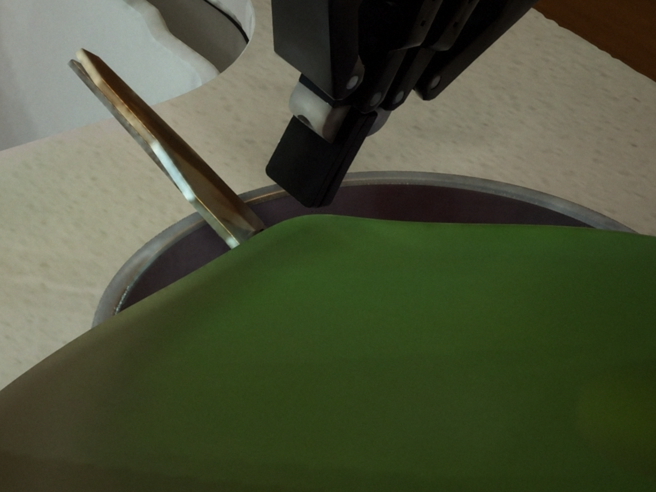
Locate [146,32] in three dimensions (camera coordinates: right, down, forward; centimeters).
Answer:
(-8.5, -10.0, 115.9)

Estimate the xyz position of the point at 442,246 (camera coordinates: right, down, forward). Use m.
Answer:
(0.025, 0.000, 0.550)

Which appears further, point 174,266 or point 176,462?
point 174,266

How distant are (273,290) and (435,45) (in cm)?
25.4

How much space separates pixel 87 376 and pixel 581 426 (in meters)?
0.097

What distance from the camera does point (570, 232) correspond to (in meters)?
0.555

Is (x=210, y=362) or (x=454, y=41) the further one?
(x=454, y=41)

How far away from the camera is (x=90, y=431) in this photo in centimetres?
46.4

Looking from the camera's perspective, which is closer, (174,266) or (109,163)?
(174,266)

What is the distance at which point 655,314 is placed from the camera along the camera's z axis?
0.526 m

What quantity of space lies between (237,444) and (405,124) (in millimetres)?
582

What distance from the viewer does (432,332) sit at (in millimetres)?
511

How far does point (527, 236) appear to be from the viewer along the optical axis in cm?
55.3

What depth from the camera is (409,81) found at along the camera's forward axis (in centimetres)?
77.6

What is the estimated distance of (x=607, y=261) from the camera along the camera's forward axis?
0.544 metres

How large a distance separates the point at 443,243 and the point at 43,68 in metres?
0.728

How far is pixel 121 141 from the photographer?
3.347 feet

